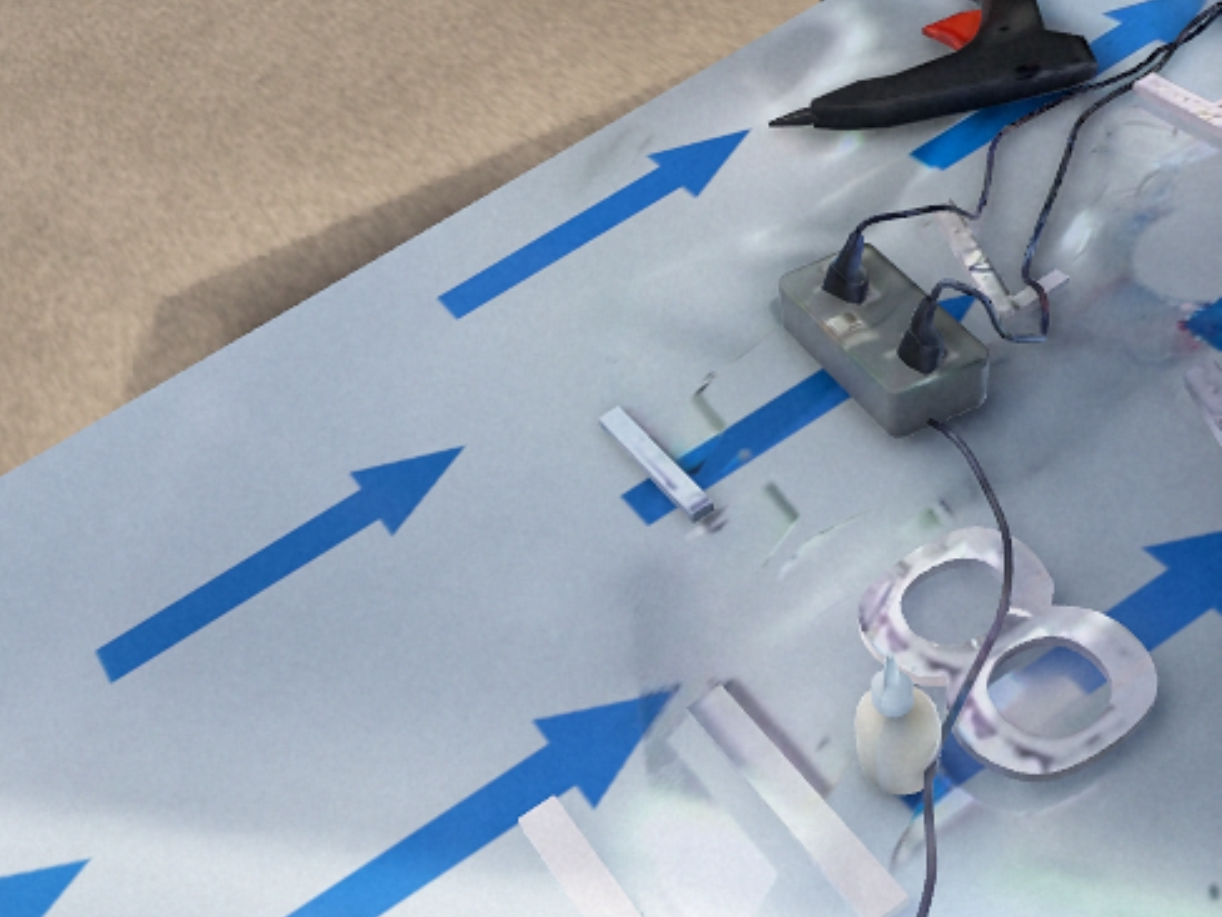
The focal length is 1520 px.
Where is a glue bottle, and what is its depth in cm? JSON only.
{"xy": [905, 750], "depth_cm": 74.7}
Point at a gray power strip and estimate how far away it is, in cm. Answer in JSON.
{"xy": [835, 326], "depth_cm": 94.3}
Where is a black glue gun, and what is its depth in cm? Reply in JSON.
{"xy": [1002, 56], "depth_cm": 109.9}
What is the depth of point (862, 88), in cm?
111.4
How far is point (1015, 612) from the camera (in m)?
0.823
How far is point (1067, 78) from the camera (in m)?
1.082
